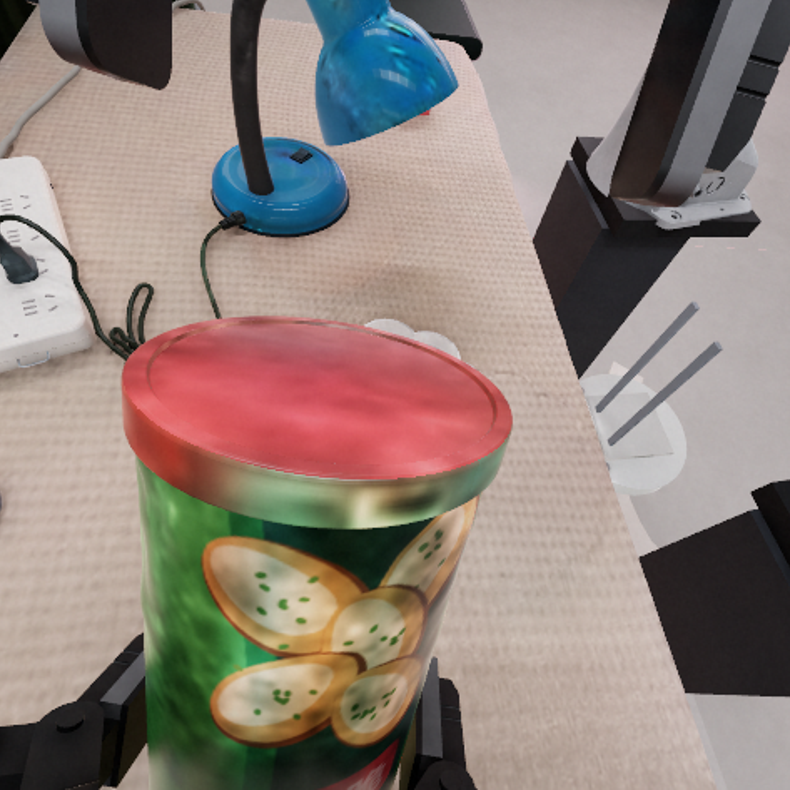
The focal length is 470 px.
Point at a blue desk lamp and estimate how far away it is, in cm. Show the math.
Pixel: (383, 92)
Opposite edges: (315, 67), (442, 52)
Size in pixels = sqrt((442 - 315)**2 + (67 - 52)**2) = 128 px
Actual size ~ 9.1 cm
Distance = focal length * actual size / size in pixels = 470 * 9.1 / 128 = 33.4 cm
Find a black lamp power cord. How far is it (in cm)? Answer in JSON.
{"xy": [44, 232], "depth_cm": 35.0}
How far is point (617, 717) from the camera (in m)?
0.31
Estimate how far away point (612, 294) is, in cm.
71.0
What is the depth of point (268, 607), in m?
0.07
